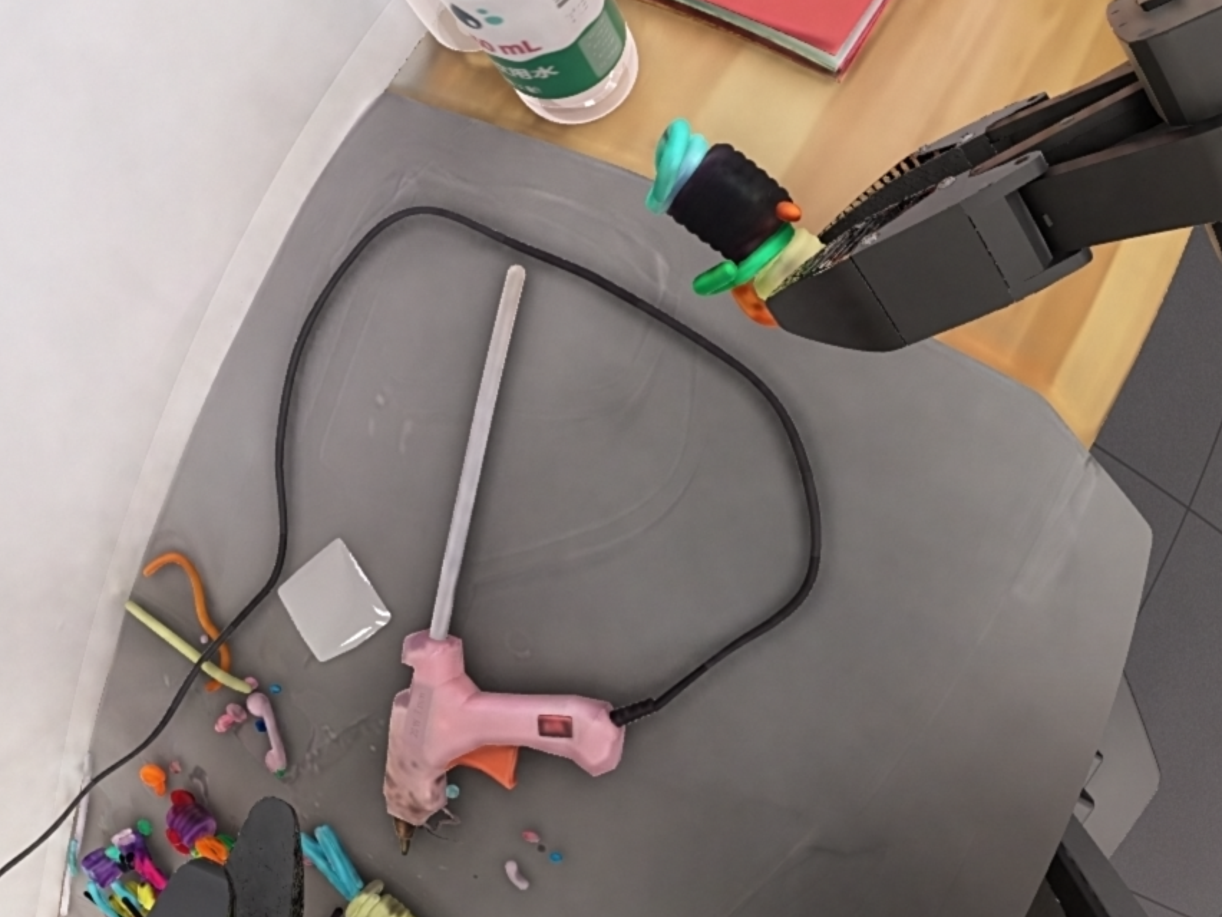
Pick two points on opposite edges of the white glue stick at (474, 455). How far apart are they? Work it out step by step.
Physical span ≈ 17.6 cm
Edge pixels: (435, 639), (516, 265)
Span in the image = √((516 - 435)² + (639 - 265)²) = 383 px
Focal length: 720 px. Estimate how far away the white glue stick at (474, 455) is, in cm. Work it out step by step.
Depth = focal length × physical span / span in the image = 720 × 17.6 / 383 = 33.1 cm
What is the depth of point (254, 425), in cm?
37.6
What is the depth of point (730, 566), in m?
0.308
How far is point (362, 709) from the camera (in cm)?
35.7
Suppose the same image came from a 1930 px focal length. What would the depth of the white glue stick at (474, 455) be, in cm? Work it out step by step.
Depth = focal length × physical span / span in the image = 1930 × 17.6 / 383 = 88.7 cm
